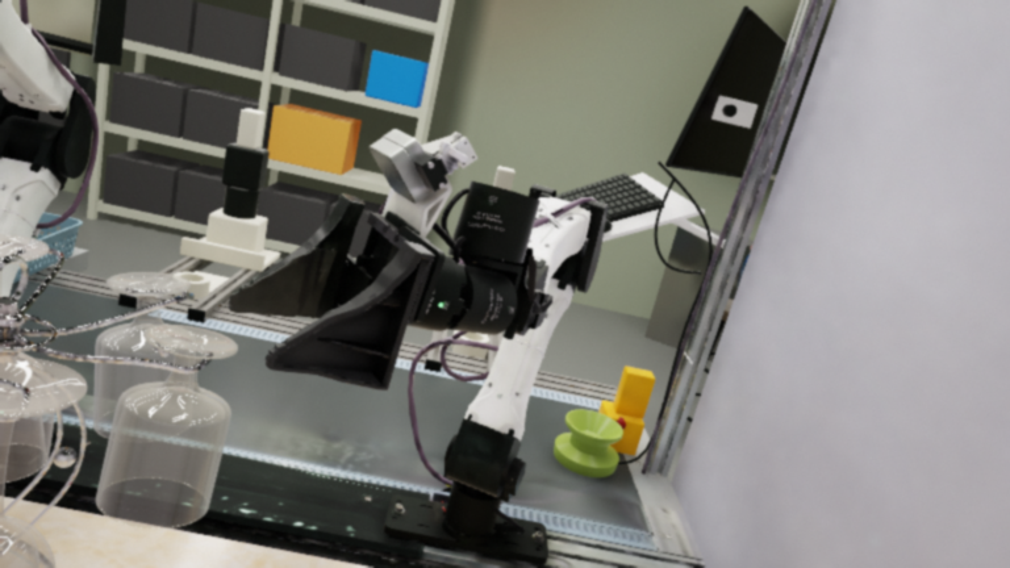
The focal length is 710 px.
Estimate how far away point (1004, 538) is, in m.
0.49
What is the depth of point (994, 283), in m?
0.55
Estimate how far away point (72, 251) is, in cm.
144.8
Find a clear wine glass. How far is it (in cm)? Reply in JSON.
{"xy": [171, 446], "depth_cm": 43.1}
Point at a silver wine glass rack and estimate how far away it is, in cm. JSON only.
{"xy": [11, 313], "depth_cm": 43.7}
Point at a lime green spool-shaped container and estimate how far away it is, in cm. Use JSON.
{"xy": [575, 447], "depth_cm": 110.0}
